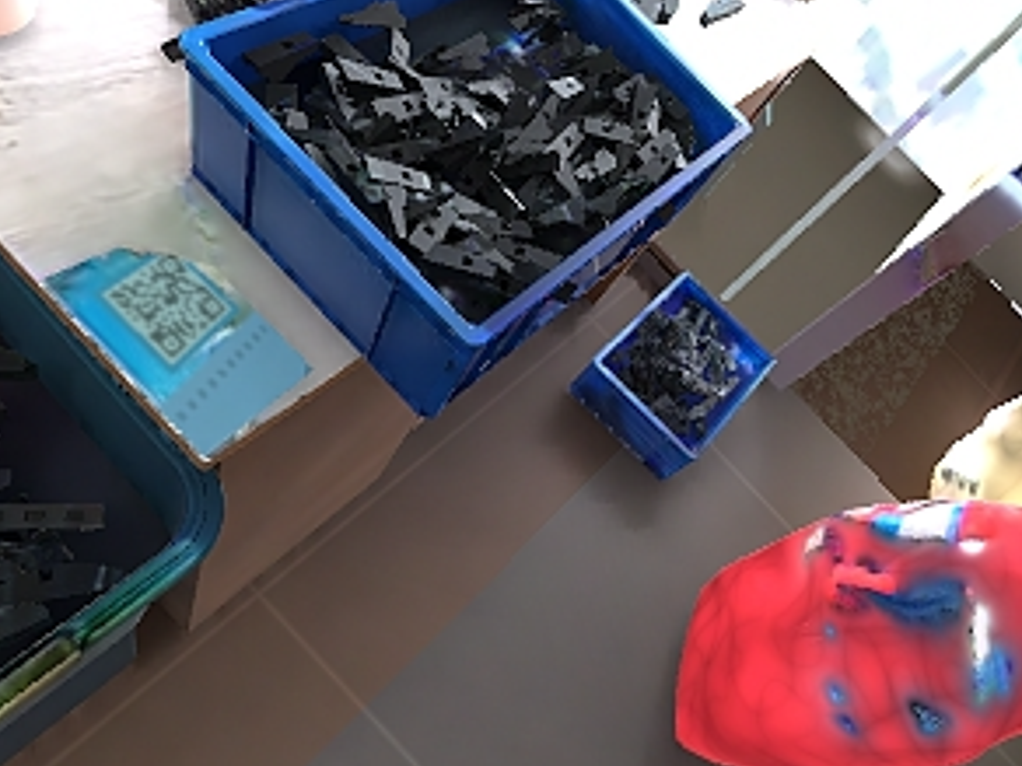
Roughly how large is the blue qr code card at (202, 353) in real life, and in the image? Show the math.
Physical span ~ 14.2 cm
Opposite edges: (107, 252), (258, 413)
Apparent span = sqrt((258 - 107)**2 + (413 - 252)**2) = 221 px
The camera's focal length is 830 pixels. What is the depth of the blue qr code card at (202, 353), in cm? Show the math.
Distance = focal length * physical span / apparent span = 830 * 14.2 / 221 = 53.3 cm
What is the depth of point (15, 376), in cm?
52.8
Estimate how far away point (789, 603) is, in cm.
118.5
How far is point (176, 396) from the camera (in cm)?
51.0
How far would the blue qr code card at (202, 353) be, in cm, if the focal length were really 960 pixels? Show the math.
Distance = focal length * physical span / apparent span = 960 * 14.2 / 221 = 61.7 cm
